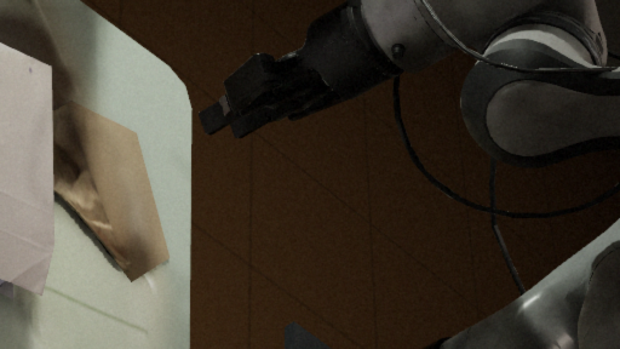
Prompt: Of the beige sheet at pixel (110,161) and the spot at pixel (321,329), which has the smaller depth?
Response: the beige sheet at pixel (110,161)

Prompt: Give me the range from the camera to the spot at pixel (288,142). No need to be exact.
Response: around 358 centimeters

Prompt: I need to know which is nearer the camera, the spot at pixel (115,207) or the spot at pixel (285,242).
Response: the spot at pixel (115,207)

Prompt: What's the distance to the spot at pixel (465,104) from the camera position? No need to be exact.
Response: around 143 centimeters

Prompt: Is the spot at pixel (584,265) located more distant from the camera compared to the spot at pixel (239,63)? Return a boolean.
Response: false

